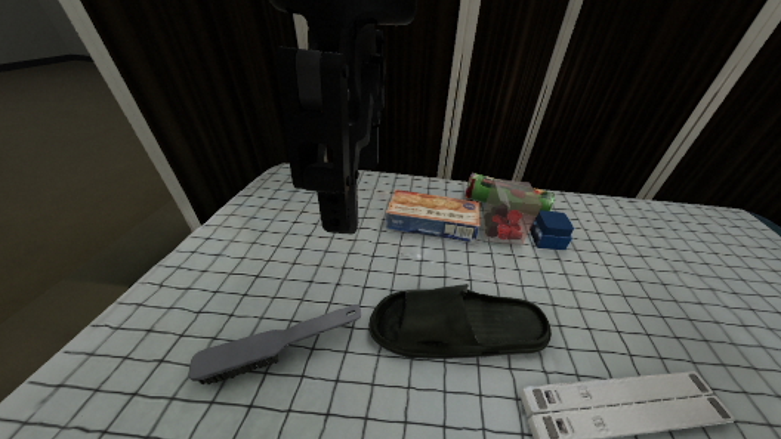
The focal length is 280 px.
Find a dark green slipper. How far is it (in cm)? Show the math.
Position in the image: (505, 322)
Opposite edges: (368, 327), (545, 316)
Apparent size = √((545 − 368)² + (327 − 316)²) = 177 px
True size ≈ 27.3 cm
Depth = focal length × true size ÷ apparent size = 280 × 27.3 ÷ 177 = 43.2 cm
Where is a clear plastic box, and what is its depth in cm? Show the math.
Position in the image: (509, 226)
Opposite edges: (507, 243), (514, 180)
Apparent size = √((514 − 507)² + (243 − 180)²) = 63 px
True size ≈ 13.3 cm
Depth = focal length × true size ÷ apparent size = 280 × 13.3 ÷ 63 = 59.1 cm
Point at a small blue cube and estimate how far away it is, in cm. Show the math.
Position in the image: (545, 234)
Opposite edges: (549, 249), (553, 211)
Apparent size = √((553 − 549)² + (249 − 211)²) = 38 px
True size ≈ 8.1 cm
Depth = focal length × true size ÷ apparent size = 280 × 8.1 ÷ 38 = 59.7 cm
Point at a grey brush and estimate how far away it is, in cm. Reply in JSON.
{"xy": [225, 359], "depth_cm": 34.1}
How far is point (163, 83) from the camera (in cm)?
71.0
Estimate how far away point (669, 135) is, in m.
0.877
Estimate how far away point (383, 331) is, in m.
0.409
